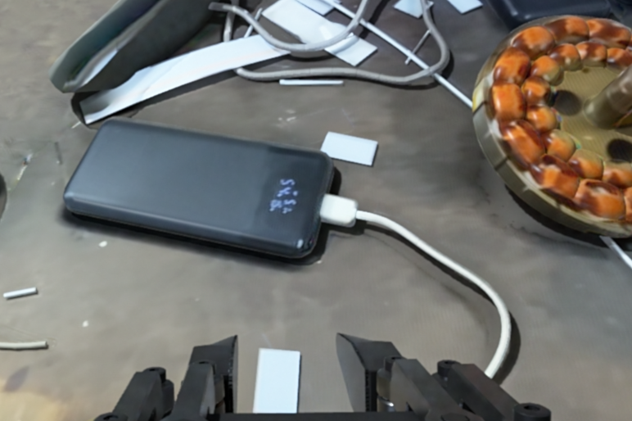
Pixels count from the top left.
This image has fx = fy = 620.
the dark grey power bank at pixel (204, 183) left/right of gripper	Left.
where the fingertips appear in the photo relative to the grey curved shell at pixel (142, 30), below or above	Below.
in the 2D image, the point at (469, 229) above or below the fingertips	Above.
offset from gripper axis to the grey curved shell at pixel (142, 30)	3 inches left, 6 inches up.
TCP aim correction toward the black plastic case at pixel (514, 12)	6 inches right, 6 inches up.
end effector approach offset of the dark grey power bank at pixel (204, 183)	5 inches.
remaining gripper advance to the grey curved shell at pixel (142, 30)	6 inches.
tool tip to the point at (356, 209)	5 inches.
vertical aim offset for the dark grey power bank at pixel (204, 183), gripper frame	2 inches up.
